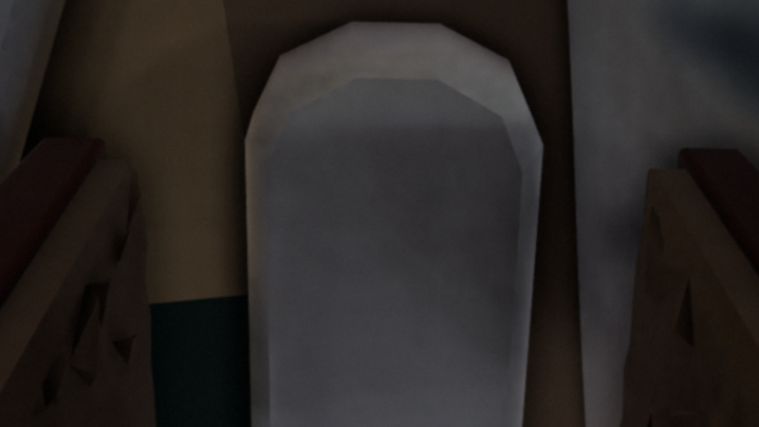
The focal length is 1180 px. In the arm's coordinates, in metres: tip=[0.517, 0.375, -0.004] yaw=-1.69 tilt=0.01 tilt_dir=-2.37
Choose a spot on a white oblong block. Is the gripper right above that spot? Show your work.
White oblong block: at (420, 424)
Spot straight below the gripper: (388, 285)
Error right in the picture ≈ 0.002 m
Error up in the picture ≈ -0.011 m
Picture right, in the arm's axes = (cos(yaw), sin(yaw)) = (cos(-1.69), sin(-1.69)) = (-0.119, -0.993)
Picture up, in the arm's axes = (-sin(yaw), cos(yaw)) = (0.993, -0.119)
Move = error right · picture right + error up · picture up = 0.002 · (-0.119, -0.993) + (-0.011) · (0.993, -0.119) = (-0.011, -0.001) m
New position = tip + move = (0.517, 0.375) + (-0.011, -0.001) = (0.506, 0.374) m
Length of the move = √((-0.011)² + (-0.001)²) = 0.011 m
Lined up (within 0.02 m)? 0.011 < 0.02, so yes
